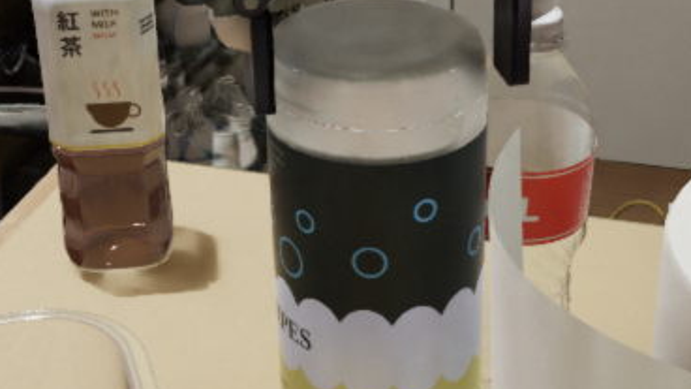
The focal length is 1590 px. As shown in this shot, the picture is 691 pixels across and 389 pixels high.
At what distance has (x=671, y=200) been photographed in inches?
96.99

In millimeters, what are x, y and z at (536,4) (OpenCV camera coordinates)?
(67, -67, 563)

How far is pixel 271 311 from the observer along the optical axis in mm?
827

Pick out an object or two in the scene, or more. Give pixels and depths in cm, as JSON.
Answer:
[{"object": "bottle", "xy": [100, 81], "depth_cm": 80.3}, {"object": "wipes canister", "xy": [342, 307], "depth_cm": 60.6}]

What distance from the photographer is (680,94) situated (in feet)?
8.136

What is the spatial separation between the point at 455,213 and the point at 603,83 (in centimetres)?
195.5

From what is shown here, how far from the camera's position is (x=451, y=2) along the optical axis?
99.31 inches

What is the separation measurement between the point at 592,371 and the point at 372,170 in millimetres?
267

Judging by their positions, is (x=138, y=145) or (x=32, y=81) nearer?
(x=138, y=145)

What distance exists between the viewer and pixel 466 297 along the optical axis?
62.2 centimetres

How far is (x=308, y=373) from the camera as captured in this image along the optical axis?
0.631 metres

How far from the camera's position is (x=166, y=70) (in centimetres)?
203.5

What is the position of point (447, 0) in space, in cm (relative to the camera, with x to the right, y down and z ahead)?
(16.1, -30.5, 252.0)

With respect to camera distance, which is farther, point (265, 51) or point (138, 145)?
point (138, 145)

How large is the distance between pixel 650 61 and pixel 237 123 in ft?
2.254

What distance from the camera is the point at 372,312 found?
0.605 meters

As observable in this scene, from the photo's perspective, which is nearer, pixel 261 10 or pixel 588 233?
pixel 261 10

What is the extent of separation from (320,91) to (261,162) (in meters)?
1.592
